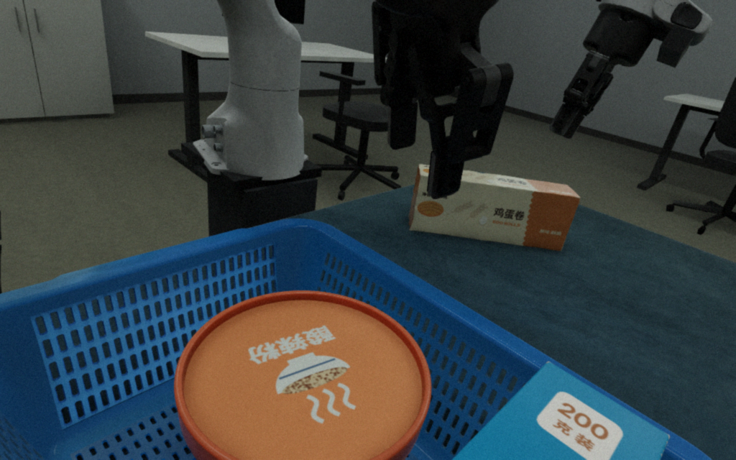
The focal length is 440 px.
viewer distance to pixel x=497, y=187 - 61 centimeters.
the orange box at x=534, y=212 vs the blue basket at x=40, y=436 farther - The orange box.
farther from viewpoint pixel x=251, y=411 vs pixel x=259, y=13 - Pixel x=259, y=13.
pixel x=369, y=347 distance to camera - 23 centimeters.
camera range to pixel x=611, y=6 - 56 centimeters.
the orange box at x=534, y=212 ↔ the blue basket at x=40, y=436 distance - 58 centimeters.
